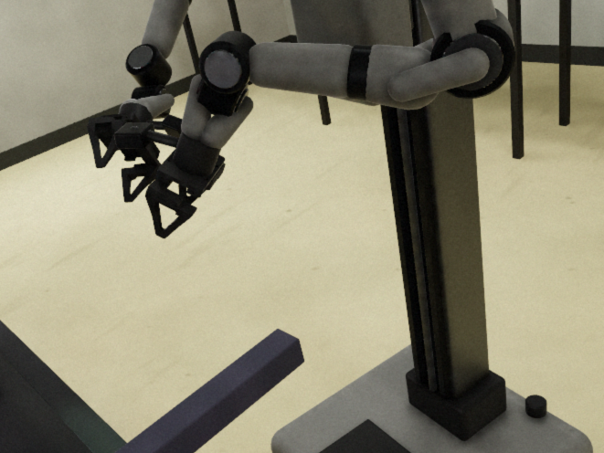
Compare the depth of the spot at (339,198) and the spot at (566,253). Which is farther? That would be the spot at (339,198).
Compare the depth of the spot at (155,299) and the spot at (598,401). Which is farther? That would be the spot at (155,299).
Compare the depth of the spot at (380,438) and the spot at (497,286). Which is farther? That would be the spot at (497,286).
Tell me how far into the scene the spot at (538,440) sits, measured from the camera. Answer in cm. The spot at (538,440) sits about 127 centimeters away.
